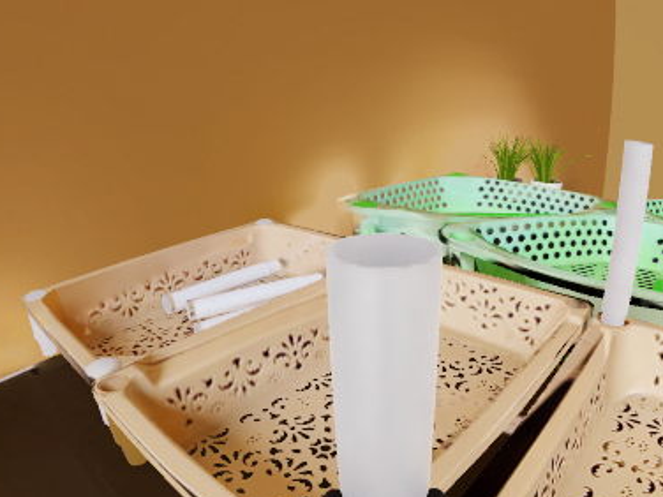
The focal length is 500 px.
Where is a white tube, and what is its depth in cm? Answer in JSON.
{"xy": [387, 467], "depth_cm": 8.5}
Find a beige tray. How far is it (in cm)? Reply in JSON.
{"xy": [258, 374], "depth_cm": 33.0}
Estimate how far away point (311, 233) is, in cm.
51.5
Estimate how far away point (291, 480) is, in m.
0.255
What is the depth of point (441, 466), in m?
0.200
